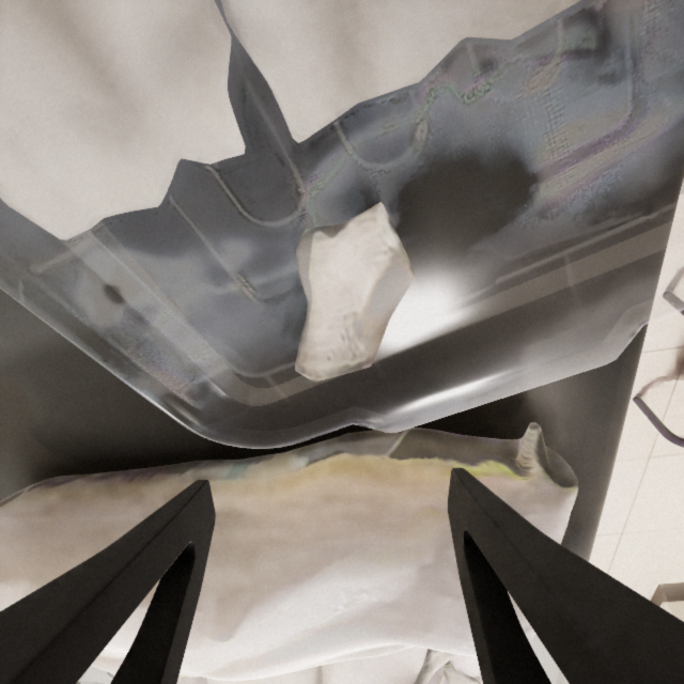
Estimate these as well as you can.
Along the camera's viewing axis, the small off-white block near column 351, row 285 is 0.16 metres out.
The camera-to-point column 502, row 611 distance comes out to 0.09 metres.
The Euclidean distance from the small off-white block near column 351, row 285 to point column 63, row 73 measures 0.11 metres.
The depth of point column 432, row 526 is 0.15 metres.
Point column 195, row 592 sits 0.10 metres from the camera.
